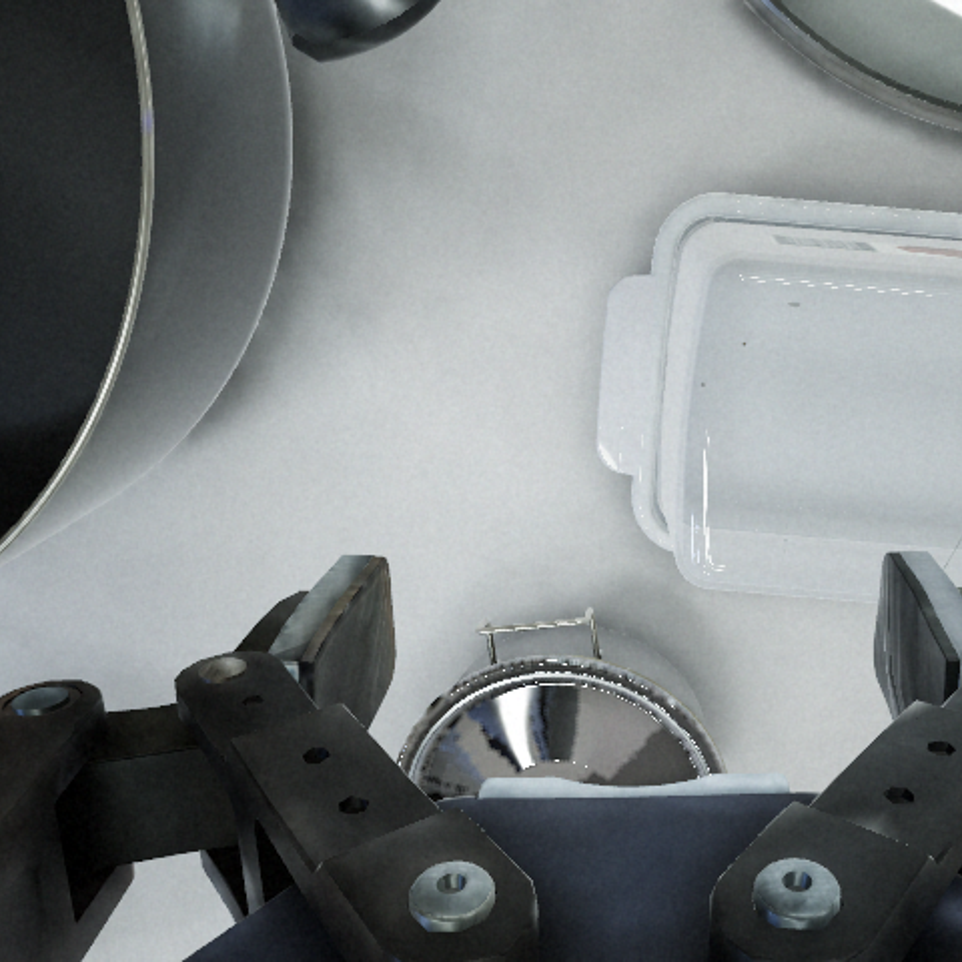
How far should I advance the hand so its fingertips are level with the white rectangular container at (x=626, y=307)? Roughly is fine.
~12 centimeters

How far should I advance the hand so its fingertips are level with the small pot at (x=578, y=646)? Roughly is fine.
~12 centimeters

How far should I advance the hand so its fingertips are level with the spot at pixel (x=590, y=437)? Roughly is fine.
~14 centimeters

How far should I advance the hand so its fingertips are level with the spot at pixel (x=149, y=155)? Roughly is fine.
~4 centimeters

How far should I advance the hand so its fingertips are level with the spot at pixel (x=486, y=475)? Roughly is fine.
~14 centimeters

